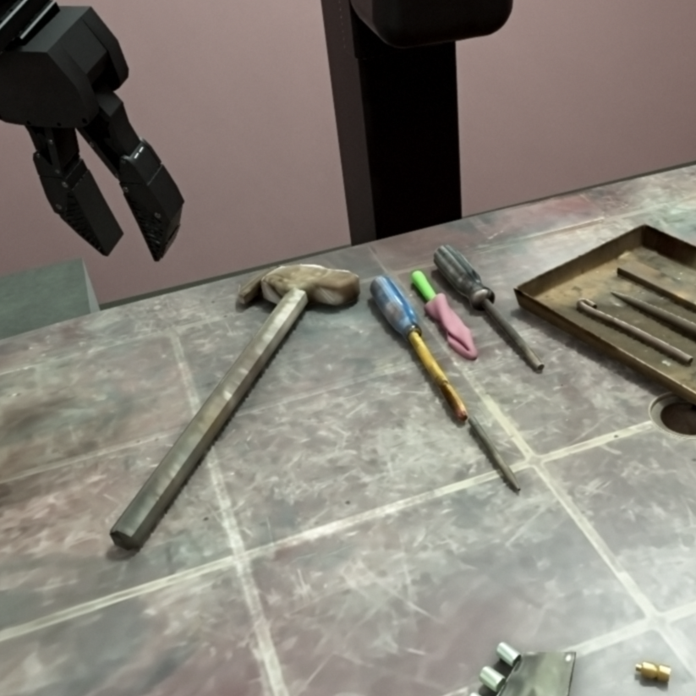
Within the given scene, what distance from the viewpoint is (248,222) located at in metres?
2.431

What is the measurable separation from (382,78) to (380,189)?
0.165 m

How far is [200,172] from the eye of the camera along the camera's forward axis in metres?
2.316

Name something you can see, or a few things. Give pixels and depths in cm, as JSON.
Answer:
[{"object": "flat metal chisel", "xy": [658, 280], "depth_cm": 76.1}, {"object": "blue handled screwdriver", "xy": [397, 315], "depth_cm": 74.9}]

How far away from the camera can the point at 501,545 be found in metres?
0.541

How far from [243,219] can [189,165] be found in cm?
21.4

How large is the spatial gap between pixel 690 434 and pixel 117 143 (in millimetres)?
479

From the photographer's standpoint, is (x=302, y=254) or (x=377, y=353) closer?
(x=377, y=353)

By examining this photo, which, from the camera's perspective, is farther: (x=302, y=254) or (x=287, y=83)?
(x=302, y=254)

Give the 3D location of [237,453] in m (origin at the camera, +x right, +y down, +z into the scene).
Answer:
(-0.084, 0.081, 0.647)

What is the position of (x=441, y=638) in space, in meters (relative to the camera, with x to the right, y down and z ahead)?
(0.055, 0.170, 0.488)

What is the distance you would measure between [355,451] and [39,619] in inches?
9.47

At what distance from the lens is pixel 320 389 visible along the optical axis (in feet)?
2.305

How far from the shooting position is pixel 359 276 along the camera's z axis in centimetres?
85.0

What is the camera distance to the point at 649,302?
0.746 meters

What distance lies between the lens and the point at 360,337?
0.761 meters

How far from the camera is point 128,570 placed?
22.10 inches

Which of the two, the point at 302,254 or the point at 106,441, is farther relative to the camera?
the point at 302,254
